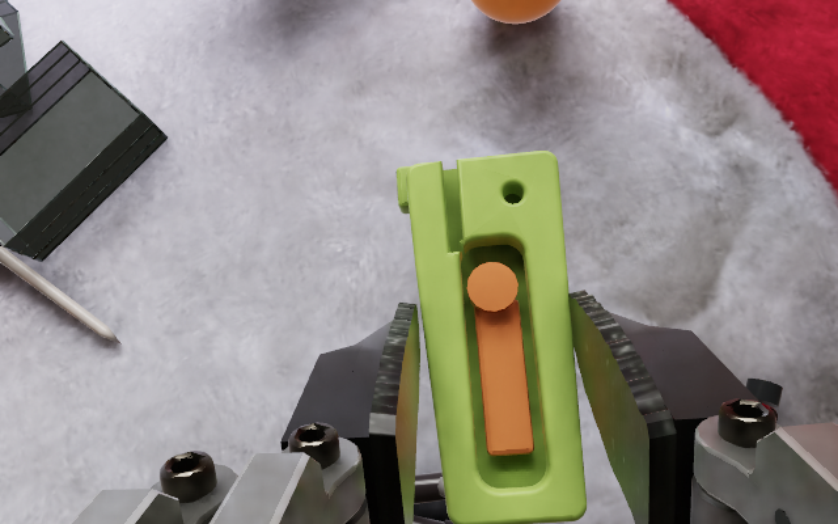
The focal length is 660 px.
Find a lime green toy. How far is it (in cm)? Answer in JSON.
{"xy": [462, 227], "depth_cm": 13.3}
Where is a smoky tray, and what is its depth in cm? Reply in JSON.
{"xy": [62, 126], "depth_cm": 24.6}
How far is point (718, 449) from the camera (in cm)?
6.8
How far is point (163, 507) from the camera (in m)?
0.058
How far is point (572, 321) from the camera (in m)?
0.124
